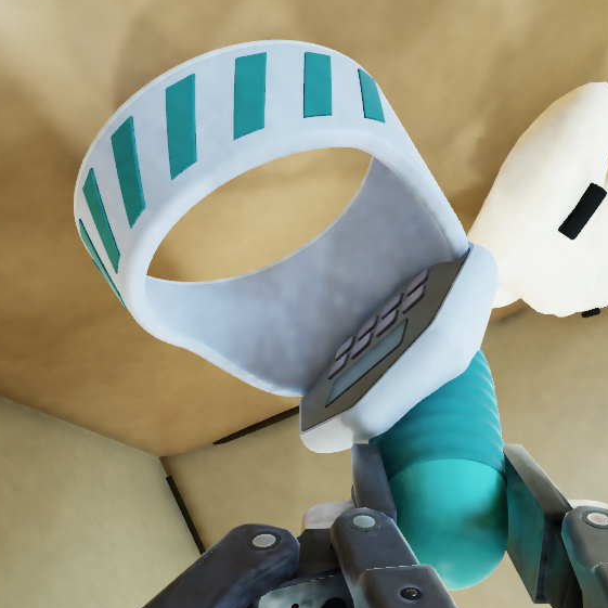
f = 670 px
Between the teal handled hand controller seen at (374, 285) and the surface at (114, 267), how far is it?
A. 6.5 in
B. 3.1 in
B
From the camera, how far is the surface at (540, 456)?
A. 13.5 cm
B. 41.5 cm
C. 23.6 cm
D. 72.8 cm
B
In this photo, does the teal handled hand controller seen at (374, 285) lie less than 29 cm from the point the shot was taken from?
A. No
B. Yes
B
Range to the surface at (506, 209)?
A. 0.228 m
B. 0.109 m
A
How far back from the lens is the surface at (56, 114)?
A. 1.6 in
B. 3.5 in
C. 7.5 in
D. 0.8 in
C
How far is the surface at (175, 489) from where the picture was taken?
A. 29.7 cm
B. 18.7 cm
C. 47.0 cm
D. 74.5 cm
C
